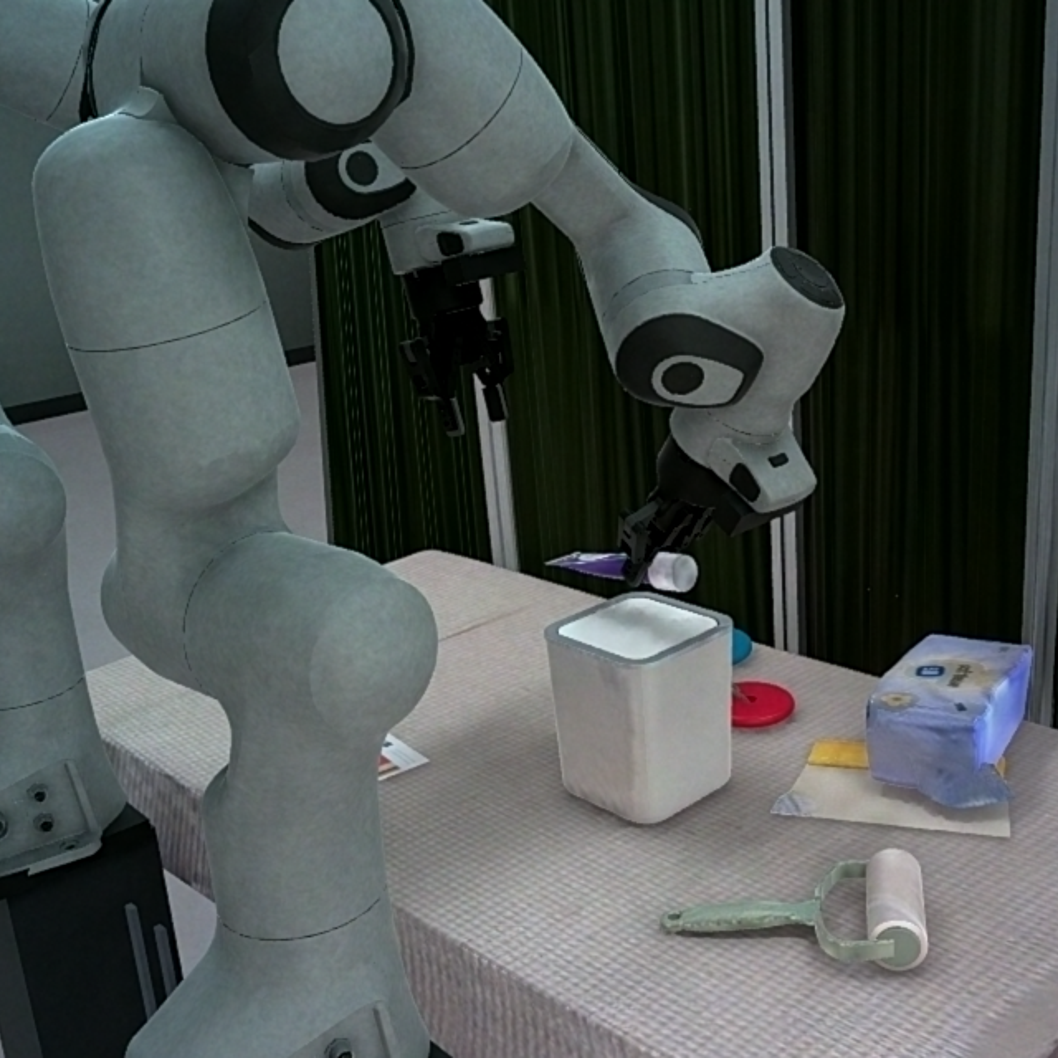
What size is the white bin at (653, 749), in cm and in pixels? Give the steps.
True span ≈ 22.5 cm
Edges: (638, 591), (638, 822)
Span in the image = 822 − 591 = 231 px
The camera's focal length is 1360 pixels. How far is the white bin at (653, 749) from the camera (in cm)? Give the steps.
Distance = focal length × true span ÷ span in the image = 1360 × 22.5 ÷ 231 = 132.5 cm
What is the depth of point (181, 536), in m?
0.796
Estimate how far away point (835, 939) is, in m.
1.025
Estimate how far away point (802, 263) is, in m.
1.033
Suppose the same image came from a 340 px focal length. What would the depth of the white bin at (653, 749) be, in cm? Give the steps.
Distance = focal length × true span ÷ span in the image = 340 × 22.5 ÷ 231 = 33.1 cm
